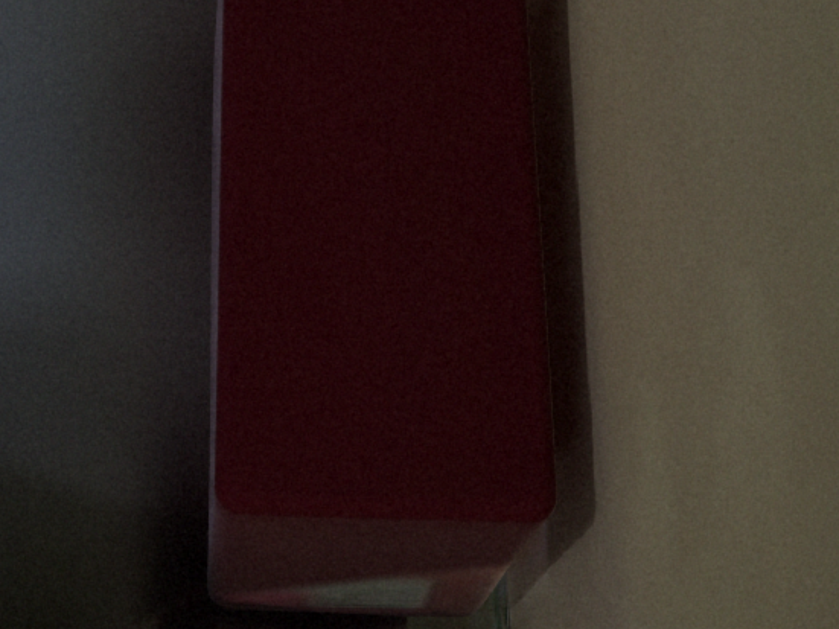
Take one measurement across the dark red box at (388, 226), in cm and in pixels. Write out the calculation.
Actual size ≈ 9.8 cm
Opposite edges: (211, 224), (540, 228)
Size in pixels = √((540 - 211)² + (228 - 224)²) = 329 px
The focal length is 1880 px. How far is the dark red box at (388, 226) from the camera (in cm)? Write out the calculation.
Distance = focal length × actual size / size in pixels = 1880 × 9.8 / 329 = 56.0 cm
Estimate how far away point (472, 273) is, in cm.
55.4
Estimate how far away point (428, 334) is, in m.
0.545
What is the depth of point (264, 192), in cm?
55.9
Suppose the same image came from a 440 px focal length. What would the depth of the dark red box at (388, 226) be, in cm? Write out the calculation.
Distance = focal length × actual size / size in pixels = 440 × 9.8 / 329 = 13.1 cm
